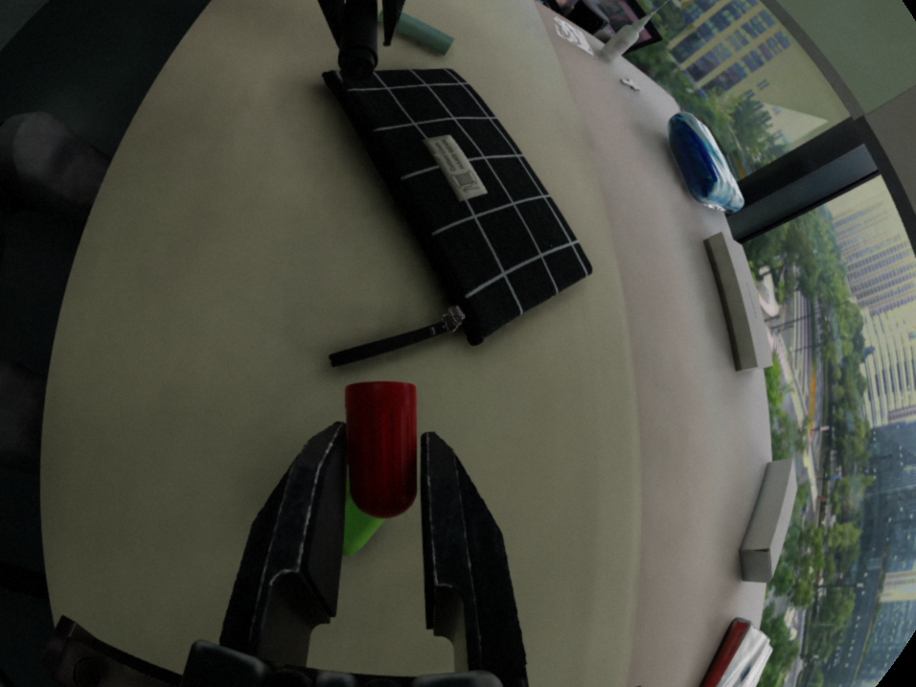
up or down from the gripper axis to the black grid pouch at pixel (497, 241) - up
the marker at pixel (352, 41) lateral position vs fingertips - 2 cm to the left
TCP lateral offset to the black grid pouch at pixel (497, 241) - 6 cm to the right
